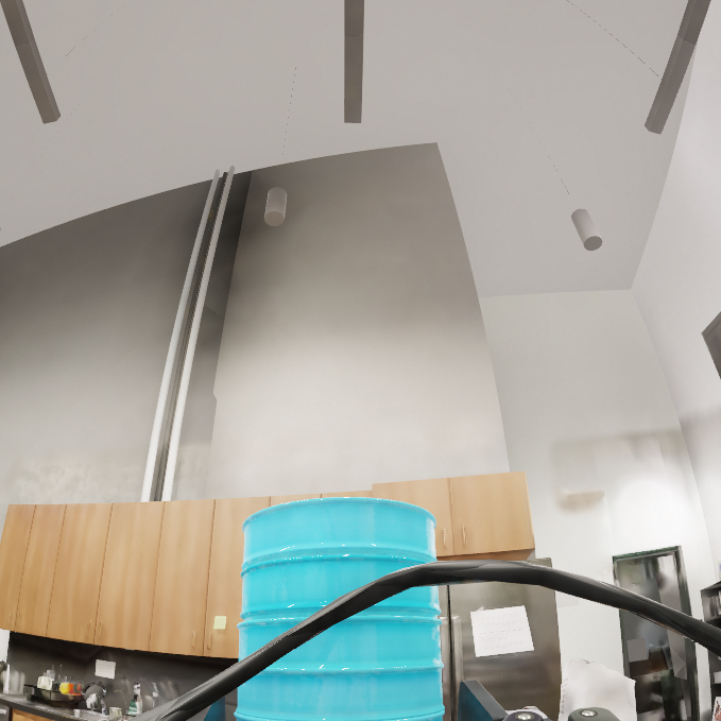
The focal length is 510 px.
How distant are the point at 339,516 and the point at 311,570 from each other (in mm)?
19

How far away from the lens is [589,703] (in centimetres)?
41.4

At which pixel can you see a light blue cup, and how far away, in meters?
(307, 532), 0.151 meters

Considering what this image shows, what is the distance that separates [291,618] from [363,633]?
2.2 cm

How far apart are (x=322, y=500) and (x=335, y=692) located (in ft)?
0.195

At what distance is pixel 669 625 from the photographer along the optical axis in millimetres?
94

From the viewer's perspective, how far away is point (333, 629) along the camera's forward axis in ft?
0.433

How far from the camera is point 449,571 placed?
0.108 meters

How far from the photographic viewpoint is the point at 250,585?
0.154 meters

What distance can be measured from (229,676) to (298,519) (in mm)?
64

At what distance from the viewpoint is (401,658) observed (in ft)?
0.433

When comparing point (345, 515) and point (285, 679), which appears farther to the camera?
point (345, 515)

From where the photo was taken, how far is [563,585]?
0.102 m

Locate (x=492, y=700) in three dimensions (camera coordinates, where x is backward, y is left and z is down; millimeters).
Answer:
(-134, -45, 107)

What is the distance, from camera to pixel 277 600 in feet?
0.465

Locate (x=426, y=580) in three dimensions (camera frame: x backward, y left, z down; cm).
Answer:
(-10.8, -1.6, 5.0)
